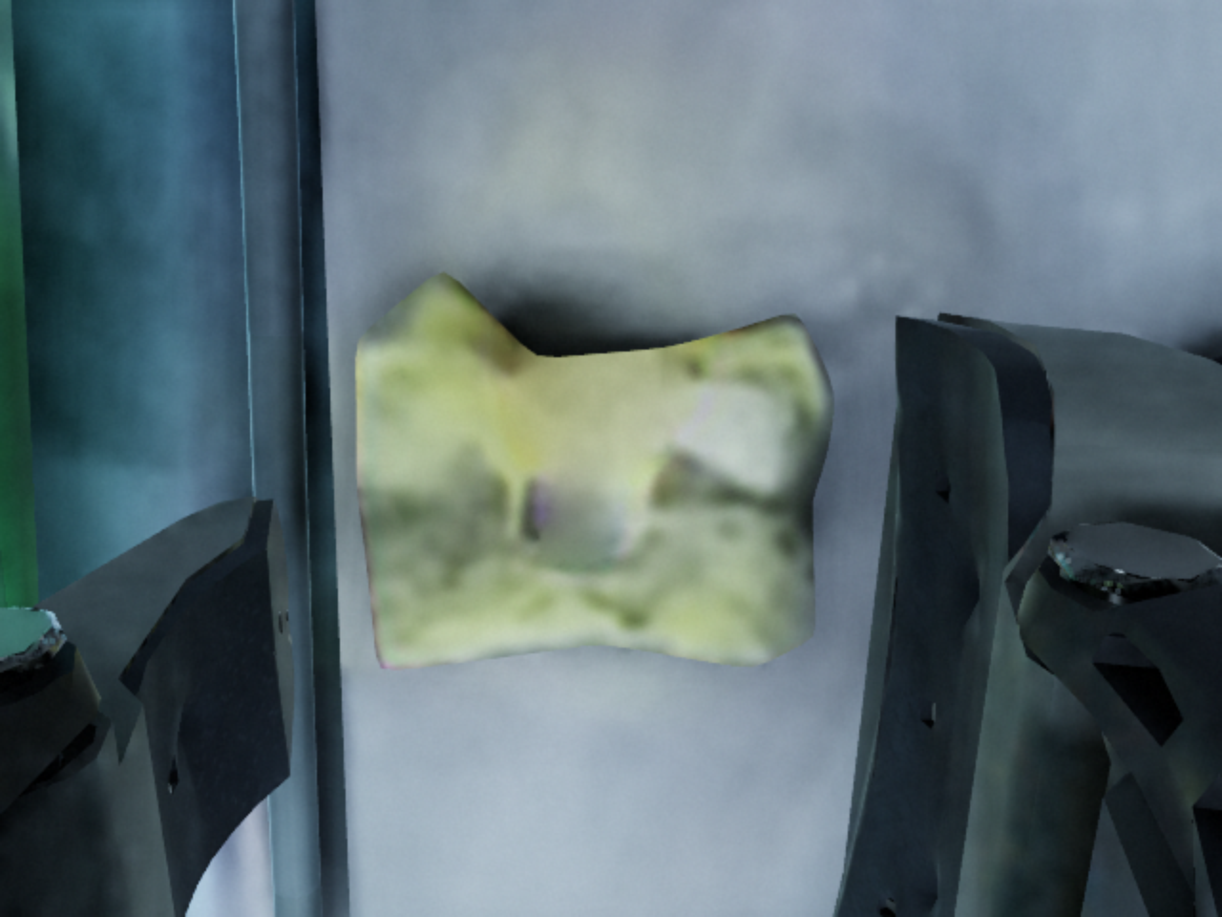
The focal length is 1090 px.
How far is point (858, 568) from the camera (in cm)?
11.7
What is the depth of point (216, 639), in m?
0.081
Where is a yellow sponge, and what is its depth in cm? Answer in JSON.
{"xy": [510, 511], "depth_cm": 9.9}
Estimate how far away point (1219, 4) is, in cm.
10.4
